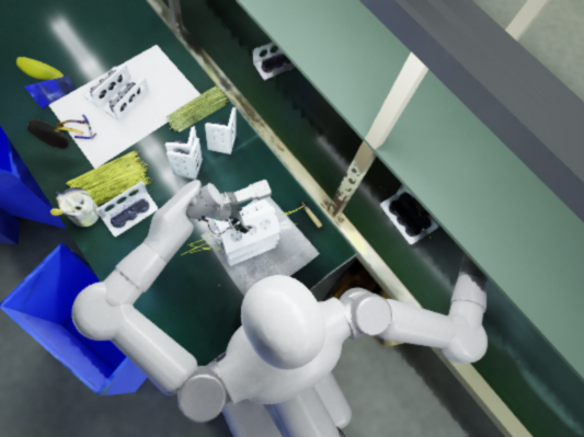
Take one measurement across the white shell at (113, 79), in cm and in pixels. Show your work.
Actual size ~ 19.6 cm
Opposite edges: (89, 101), (127, 68)
Size in the image = sqrt((127 - 89)**2 + (101 - 68)**2) = 50 px
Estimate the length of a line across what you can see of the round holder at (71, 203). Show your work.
Actual size ~ 14.7 cm
Opposite edges: (64, 191), (95, 222)
Size in the image = sqrt((95 - 64)**2 + (222 - 191)**2) = 44 px
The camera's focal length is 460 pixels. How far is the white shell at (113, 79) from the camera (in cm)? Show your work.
Distance from the camera = focal length * actual size / size in the image = 460 * 19.6 / 50 = 180.3 cm
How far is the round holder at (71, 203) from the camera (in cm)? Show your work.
Distance from the camera = focal length * actual size / size in the image = 460 * 14.7 / 44 = 153.7 cm
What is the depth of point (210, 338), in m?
1.487
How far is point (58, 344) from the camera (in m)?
1.757
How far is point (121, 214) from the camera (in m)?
1.585
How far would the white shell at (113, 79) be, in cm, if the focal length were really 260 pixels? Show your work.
Distance from the camera = focal length * actual size / size in the image = 260 * 19.6 / 50 = 101.9 cm
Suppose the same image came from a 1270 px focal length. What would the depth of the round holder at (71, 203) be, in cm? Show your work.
Distance from the camera = focal length * actual size / size in the image = 1270 * 14.7 / 44 = 424.3 cm
